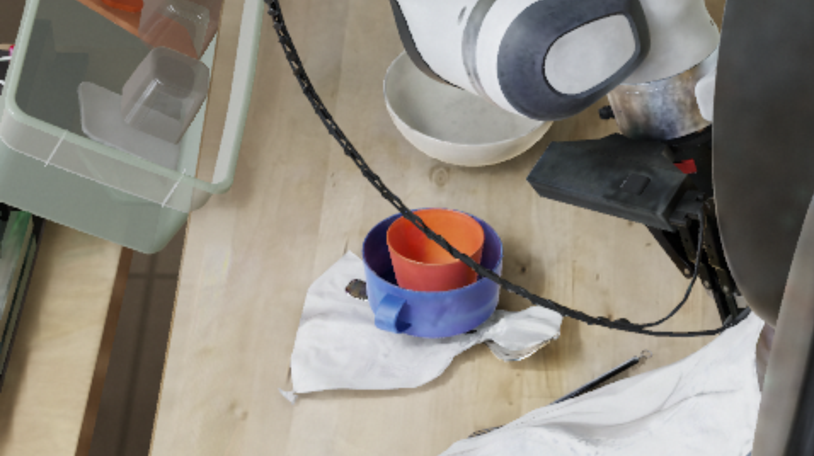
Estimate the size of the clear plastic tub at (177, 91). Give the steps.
Real size ≈ 7.5 cm
Edges: (144, 132), (183, 54)
Size in the image = √((183 - 144)² + (132 - 54)²) = 87 px
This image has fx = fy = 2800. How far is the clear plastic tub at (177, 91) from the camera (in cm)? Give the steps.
Distance from the camera = focal length × real size / size in the image = 2800 × 7.5 / 87 = 241.4 cm
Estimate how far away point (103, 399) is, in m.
3.287
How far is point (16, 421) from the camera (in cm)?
211.2
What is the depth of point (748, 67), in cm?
120.7
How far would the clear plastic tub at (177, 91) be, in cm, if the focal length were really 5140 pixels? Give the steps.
Distance from the camera = focal length × real size / size in the image = 5140 × 7.5 / 87 = 443.1 cm
